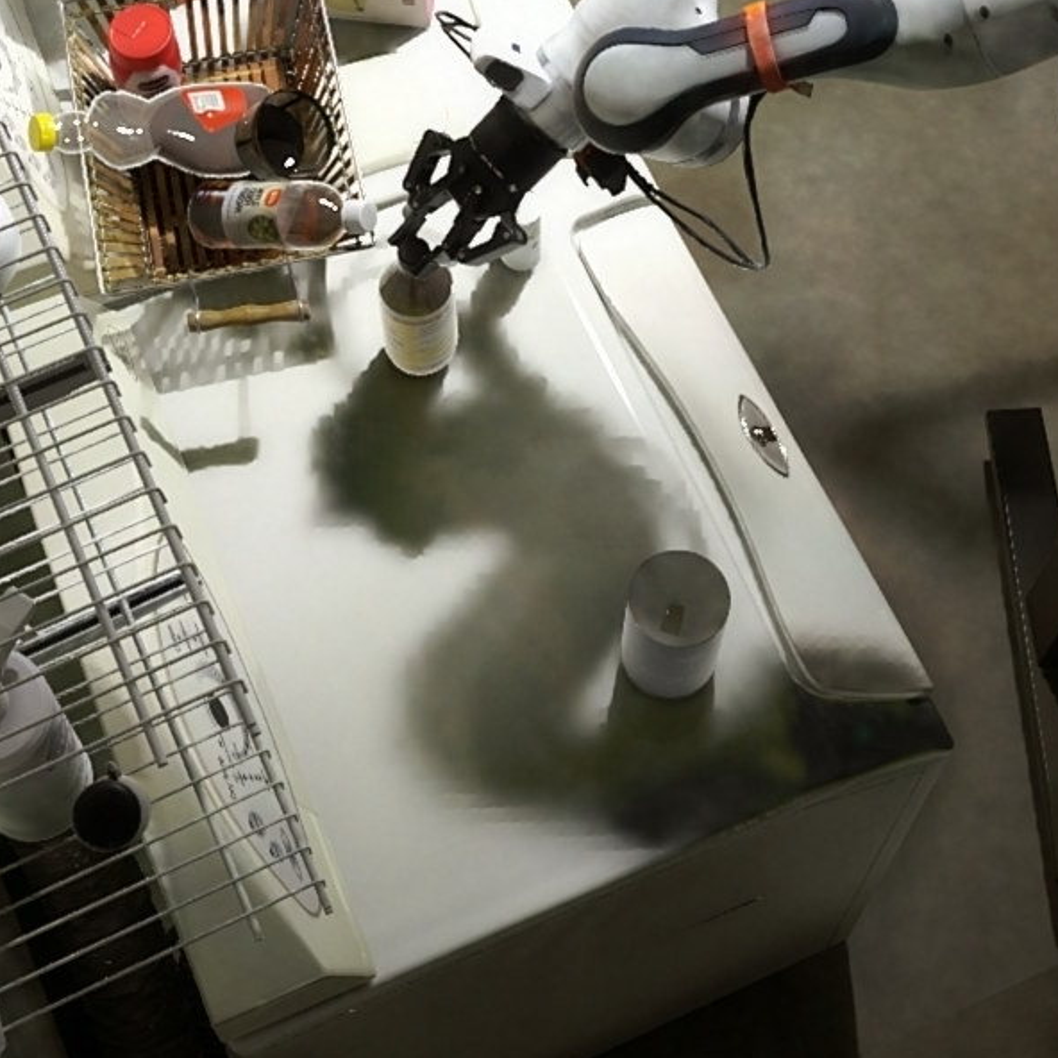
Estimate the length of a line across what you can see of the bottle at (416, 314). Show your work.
Actual span ≈ 6.8 cm
Opposite edges: (380, 317), (455, 312)
Apparent span = √((455 − 380)² + (317 − 312)²) = 75 px
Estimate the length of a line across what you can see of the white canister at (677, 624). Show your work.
Actual span ≈ 8.3 cm
Opposite edges: (625, 612), (723, 636)
Apparent span = √((723 − 625)² + (636 − 612)²) = 101 px
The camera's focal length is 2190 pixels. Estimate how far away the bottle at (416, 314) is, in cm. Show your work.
Depth = focal length × actual span / apparent span = 2190 × 6.8 / 75 = 198.6 cm
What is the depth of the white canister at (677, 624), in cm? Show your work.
Depth = focal length × actual span / apparent span = 2190 × 8.3 / 101 = 180.0 cm
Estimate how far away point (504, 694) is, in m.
1.911
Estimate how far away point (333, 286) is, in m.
2.114
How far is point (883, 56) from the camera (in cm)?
163.4
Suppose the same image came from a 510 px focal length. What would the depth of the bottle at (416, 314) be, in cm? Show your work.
Depth = focal length × actual span / apparent span = 510 × 6.8 / 75 = 46.2 cm
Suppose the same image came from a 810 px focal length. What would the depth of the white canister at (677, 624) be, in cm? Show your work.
Depth = focal length × actual span / apparent span = 810 × 8.3 / 101 = 66.6 cm
